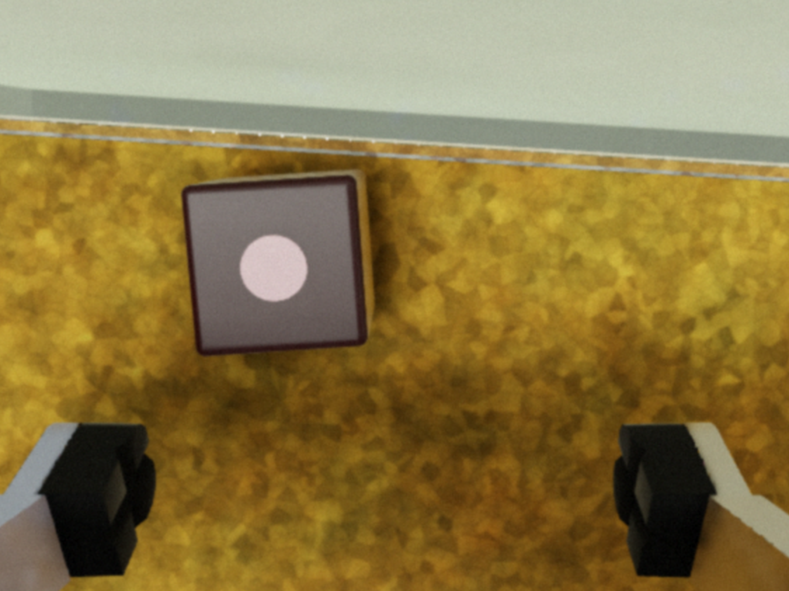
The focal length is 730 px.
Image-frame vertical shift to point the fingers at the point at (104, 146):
up
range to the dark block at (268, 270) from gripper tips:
4cm
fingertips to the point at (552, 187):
right 4cm, up 2cm and forward 7cm
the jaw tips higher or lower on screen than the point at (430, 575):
higher
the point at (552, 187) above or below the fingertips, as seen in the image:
above
